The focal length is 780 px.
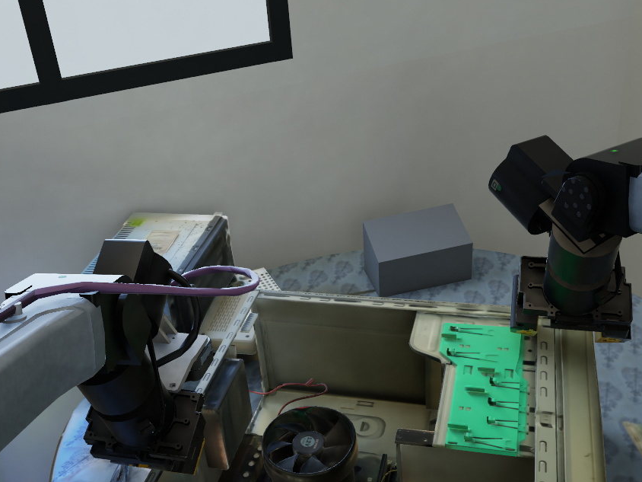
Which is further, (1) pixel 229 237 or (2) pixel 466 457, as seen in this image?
(1) pixel 229 237

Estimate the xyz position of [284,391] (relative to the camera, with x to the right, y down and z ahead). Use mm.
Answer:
(-47, 197, 1016)

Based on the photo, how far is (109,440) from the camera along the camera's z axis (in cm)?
65.0

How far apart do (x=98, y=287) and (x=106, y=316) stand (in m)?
0.024

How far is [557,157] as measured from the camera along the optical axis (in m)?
0.689

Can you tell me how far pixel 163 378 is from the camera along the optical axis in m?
0.677

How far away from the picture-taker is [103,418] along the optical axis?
0.612 meters

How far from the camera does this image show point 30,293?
46.3 centimetres

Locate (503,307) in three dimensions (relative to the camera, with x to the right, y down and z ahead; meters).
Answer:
(0.204, 0.074, 0.873)

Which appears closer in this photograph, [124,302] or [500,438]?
[124,302]

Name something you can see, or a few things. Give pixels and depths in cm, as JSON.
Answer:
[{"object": "grey block", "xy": [392, 266], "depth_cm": 118.8}]

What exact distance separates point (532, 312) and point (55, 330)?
1.517 ft

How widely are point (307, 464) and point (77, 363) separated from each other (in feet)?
1.254

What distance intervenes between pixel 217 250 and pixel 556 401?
555 mm

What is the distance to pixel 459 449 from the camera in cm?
70.1

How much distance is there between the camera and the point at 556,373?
0.770m

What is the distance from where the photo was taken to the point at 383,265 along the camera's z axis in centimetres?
118.3
